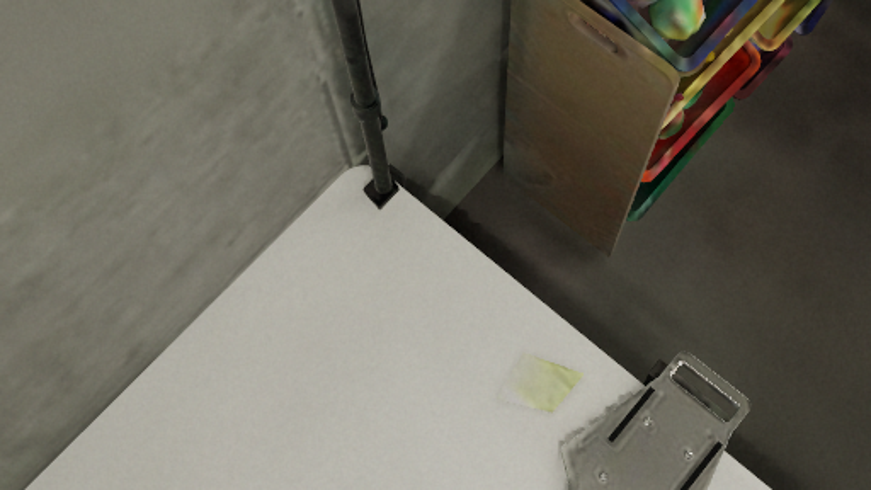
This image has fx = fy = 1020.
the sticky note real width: 0.08 metres.
